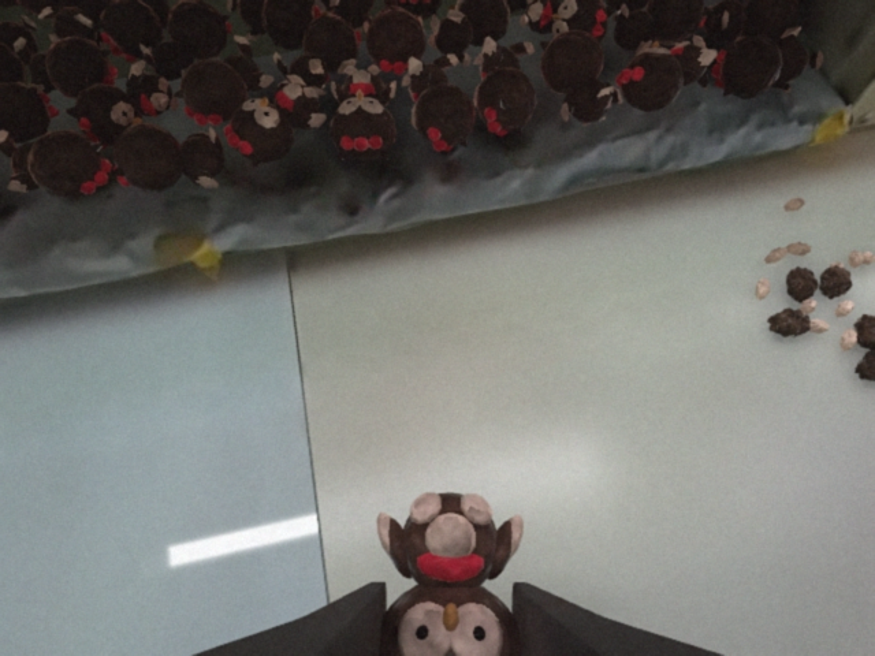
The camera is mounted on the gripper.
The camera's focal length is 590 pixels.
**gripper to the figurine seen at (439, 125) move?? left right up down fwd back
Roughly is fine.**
0.00 meters to the left, then 0.11 meters up, then 0.12 meters forward

